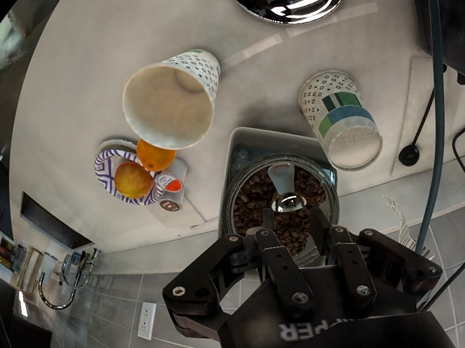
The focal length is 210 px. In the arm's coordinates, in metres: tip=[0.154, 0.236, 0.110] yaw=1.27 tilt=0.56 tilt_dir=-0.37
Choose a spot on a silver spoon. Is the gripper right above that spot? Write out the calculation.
Silver spoon: at (281, 182)
Where the gripper would land: (286, 169)
Offset right in the image ~ -0.003 m
Offset up in the image ~ -0.025 m
Image right, in the arm's axes = (cos(yaw), sin(yaw)) = (cos(1.27), sin(1.27)) = (0.296, 0.955)
Image up, in the arm's axes = (-sin(yaw), cos(yaw)) = (-0.955, 0.296)
Move = offset right * image right + offset up * image up = -0.003 * (0.296, 0.955) + (-0.025) * (-0.955, 0.296) = (0.023, -0.010) m
Goal = tip + move = (0.154, 0.236) + (0.023, -0.010) = (0.177, 0.226) m
Length of the move = sqrt(0.023**2 + (-0.010)**2) = 0.025 m
Lined up (within 0.02 m)? 0.025 >= 0.02, so no
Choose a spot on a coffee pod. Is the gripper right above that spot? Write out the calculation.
Coffee pod: at (169, 176)
Where the gripper would land: (286, 169)
Offset right in the image ~ -0.174 m
Offset up in the image ~ -0.086 m
Image right, in the arm's axes = (cos(yaw), sin(yaw)) = (cos(1.27), sin(1.27)) = (0.296, 0.955)
Image up, in the arm's axes = (-sin(yaw), cos(yaw)) = (-0.955, 0.296)
Move = offset right * image right + offset up * image up = -0.174 * (0.296, 0.955) + (-0.086) * (-0.955, 0.296) = (0.031, -0.192) m
Goal = tip + move = (0.154, 0.236) + (0.031, -0.192) = (0.185, 0.044) m
Length of the move = sqrt(0.031**2 + (-0.192)**2) = 0.194 m
Lined up (within 0.02 m)? 0.194 >= 0.02, so no
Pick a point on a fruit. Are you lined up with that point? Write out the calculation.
Fruit: at (126, 182)
Where the gripper would land: (286, 169)
Offset right in the image ~ -0.258 m
Offset up in the image ~ -0.086 m
Image right, in the arm's axes = (cos(yaw), sin(yaw)) = (cos(1.27), sin(1.27)) = (0.296, 0.955)
Image up, in the arm's axes = (-sin(yaw), cos(yaw)) = (-0.955, 0.296)
Move = offset right * image right + offset up * image up = -0.258 * (0.296, 0.955) + (-0.086) * (-0.955, 0.296) = (0.006, -0.272) m
Goal = tip + move = (0.154, 0.236) + (0.006, -0.272) = (0.160, -0.036) m
Length of the move = sqrt(0.006**2 + (-0.272)**2) = 0.272 m
Lined up (within 0.02 m)? 0.272 >= 0.02, so no
